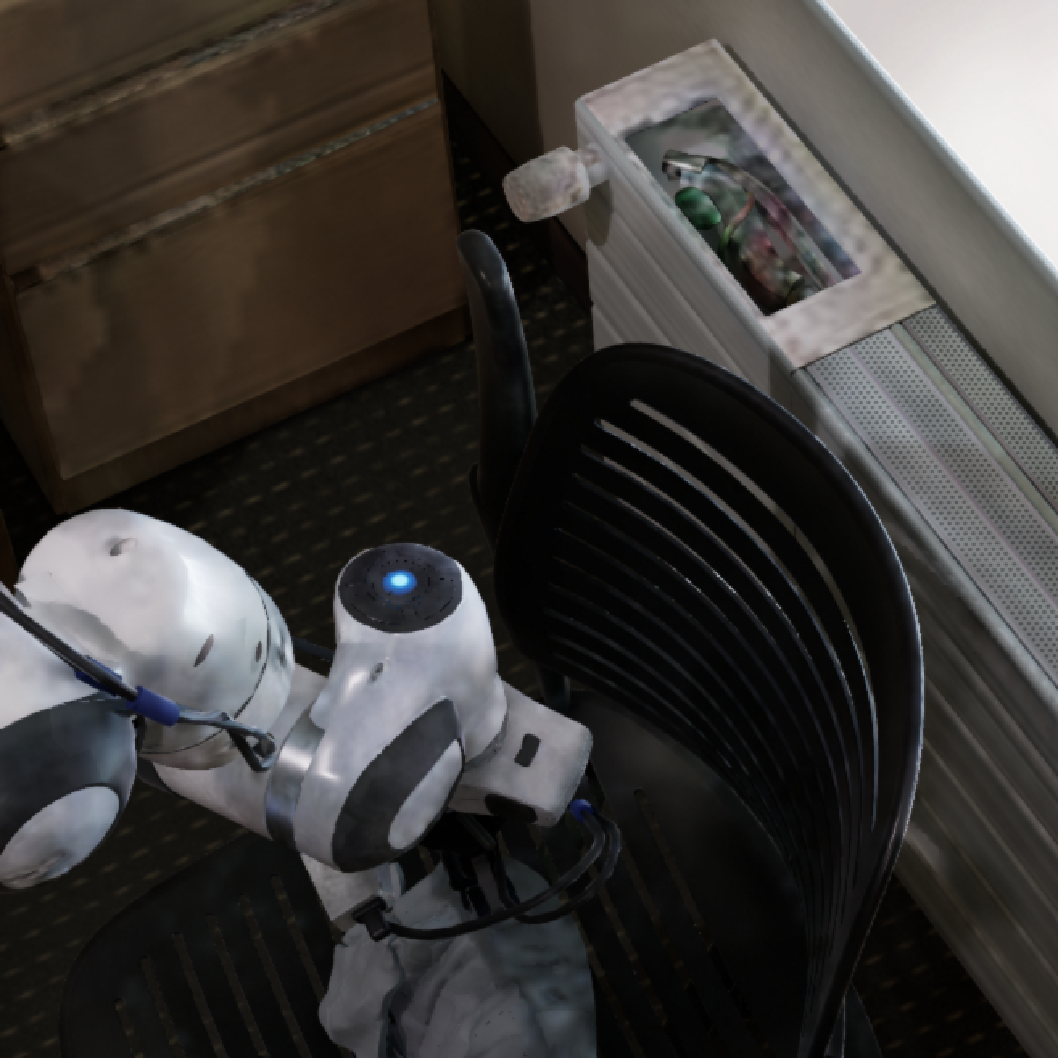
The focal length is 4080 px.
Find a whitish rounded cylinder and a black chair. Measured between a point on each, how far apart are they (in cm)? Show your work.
Whitish rounded cylinder: at (561, 173), depth ≈ 294.6 cm
Black chair: at (751, 709), depth ≈ 252.7 cm
Difference across the image ≈ 39.8 cm
Depth difference = 294.6 − 252.7 = 41.9 cm
Distance = √(difference across the image² + depth difference²) = √(39.8² + 41.9²) = 57.8 cm
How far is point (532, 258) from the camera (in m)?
3.684
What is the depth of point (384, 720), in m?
2.248
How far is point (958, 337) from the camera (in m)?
2.816
